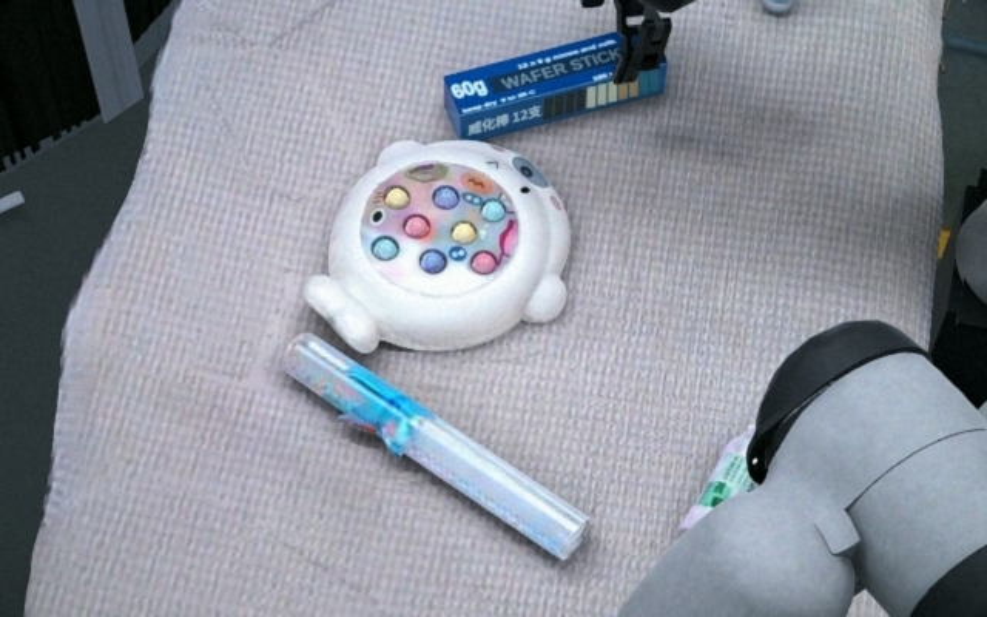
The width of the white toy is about 0.7 ft.
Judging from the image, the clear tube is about 1.0 ft long.
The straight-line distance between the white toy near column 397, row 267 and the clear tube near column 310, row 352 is 0.4 ft.
